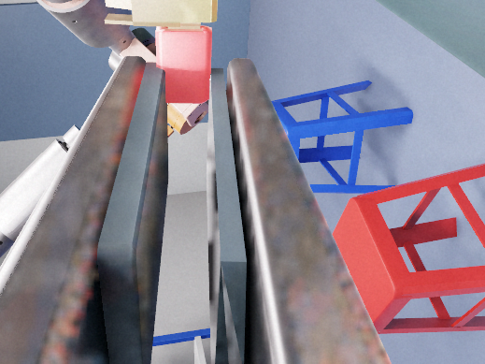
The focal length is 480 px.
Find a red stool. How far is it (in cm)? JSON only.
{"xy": [379, 256], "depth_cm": 112.6}
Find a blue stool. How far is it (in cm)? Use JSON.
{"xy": [315, 129], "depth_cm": 169.6}
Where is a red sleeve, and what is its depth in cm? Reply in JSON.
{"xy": [185, 84], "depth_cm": 7.1}
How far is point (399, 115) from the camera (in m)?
1.70
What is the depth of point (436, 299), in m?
1.37
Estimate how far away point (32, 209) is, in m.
0.53
